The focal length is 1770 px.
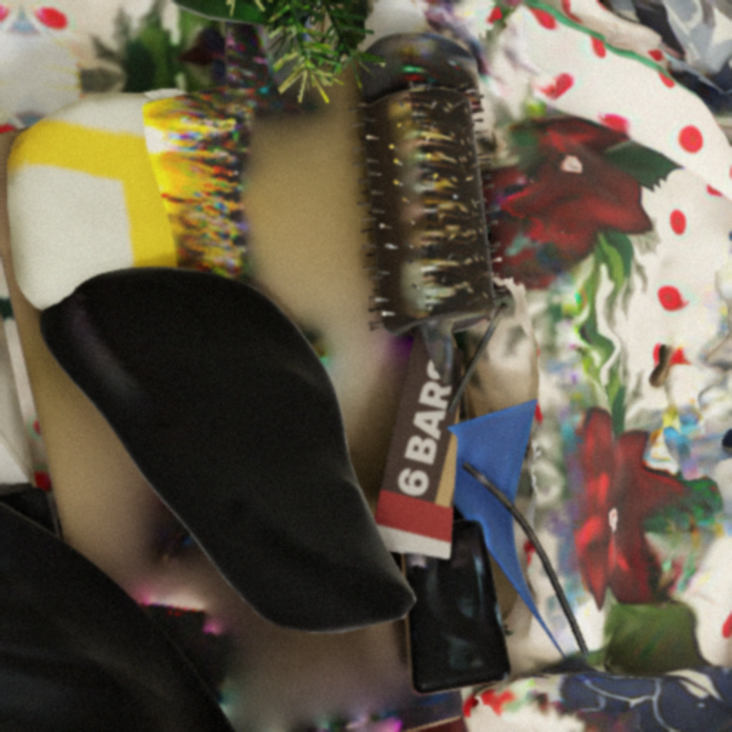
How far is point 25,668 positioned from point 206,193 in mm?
227

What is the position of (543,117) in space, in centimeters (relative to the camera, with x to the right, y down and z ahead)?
(7.9, -10.9, 78.2)

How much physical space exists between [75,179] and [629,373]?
24.8 centimetres

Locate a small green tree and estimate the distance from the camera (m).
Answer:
(276, 12), 0.745 m

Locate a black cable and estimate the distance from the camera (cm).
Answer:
(502,498), 71.6 cm

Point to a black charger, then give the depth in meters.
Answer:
[471, 621], 0.700 meters

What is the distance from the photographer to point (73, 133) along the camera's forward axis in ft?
2.454

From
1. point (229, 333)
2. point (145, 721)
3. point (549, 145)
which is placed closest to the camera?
point (145, 721)

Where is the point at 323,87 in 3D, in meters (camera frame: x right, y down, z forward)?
(-0.019, -0.122, 0.781)

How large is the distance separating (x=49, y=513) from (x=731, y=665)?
284mm

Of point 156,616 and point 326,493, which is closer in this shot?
point 326,493

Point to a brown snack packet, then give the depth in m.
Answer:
(425, 441), 0.718 m

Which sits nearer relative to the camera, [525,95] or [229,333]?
[229,333]

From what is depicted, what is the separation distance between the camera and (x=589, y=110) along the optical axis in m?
0.782

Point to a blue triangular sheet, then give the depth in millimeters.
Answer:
(488, 438), 726 millimeters

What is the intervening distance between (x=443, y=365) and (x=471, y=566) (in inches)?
3.37

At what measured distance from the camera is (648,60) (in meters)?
0.781

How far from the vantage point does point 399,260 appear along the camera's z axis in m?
0.736

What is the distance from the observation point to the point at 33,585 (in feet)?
2.254

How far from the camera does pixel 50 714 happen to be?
25.06 inches

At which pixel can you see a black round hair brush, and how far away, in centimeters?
(433, 122), 73.8 centimeters

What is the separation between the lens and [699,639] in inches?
28.30

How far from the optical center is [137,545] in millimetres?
727
